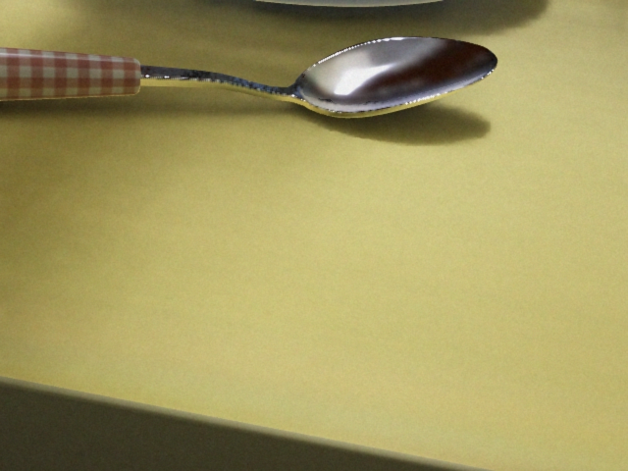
[request] What distance is there between the spoon at x=442, y=66 and the spot at pixel x=123, y=424?
(a) 0.291 m (b) 0.171 m
[reply] b
[request] Depth to the spoon at x=442, y=66, please.
(a) 0.339 m (b) 0.723 m (c) 1.540 m
[reply] a
[request] Between the spot at pixel x=10, y=463 and the spot at pixel x=521, y=83, what's closest to the camera?
(a) the spot at pixel x=521, y=83 (b) the spot at pixel x=10, y=463
[reply] b
